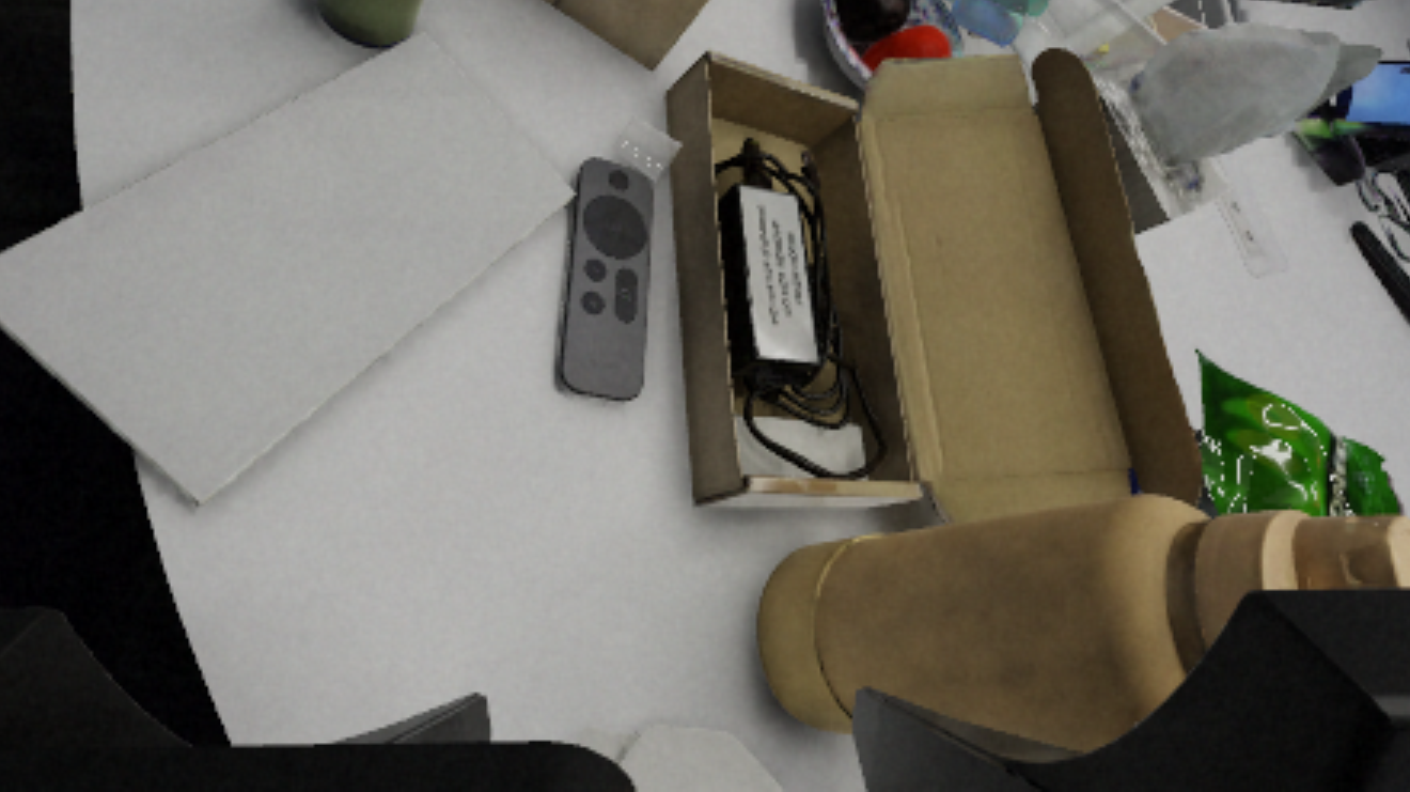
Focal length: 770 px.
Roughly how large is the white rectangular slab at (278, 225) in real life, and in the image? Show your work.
True size ≈ 22.6 cm
Edges: (76, 394), (462, 73)
Size in the image = √((462 - 76)² + (394 - 73)²) = 502 px
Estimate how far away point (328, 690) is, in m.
0.296
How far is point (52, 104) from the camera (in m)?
1.010
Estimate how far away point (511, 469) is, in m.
0.360
